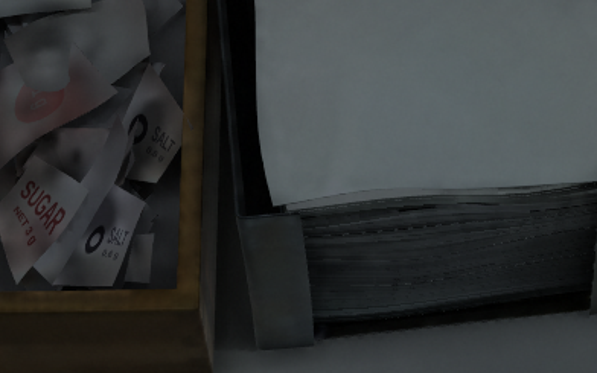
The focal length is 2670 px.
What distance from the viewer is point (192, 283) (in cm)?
90.8

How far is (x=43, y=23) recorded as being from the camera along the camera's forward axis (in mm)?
960

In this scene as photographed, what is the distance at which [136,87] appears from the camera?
956mm

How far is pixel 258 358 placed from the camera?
0.96 metres

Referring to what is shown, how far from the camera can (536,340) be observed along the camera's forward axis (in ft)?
3.15

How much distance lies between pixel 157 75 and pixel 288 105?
0.07 metres

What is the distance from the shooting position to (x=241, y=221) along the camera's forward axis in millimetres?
863

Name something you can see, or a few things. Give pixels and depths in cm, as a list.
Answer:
- salt packet [125, 207]: 92.0 cm

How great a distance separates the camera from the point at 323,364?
0.96 meters

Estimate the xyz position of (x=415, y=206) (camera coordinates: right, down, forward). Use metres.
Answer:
(0.038, 0.007, 0.880)

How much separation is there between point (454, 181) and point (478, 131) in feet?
0.06

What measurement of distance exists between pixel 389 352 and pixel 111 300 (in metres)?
0.11

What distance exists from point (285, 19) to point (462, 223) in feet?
0.30

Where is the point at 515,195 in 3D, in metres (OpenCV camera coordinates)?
(0.071, 0.003, 0.876)

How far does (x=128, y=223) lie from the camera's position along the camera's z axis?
918mm
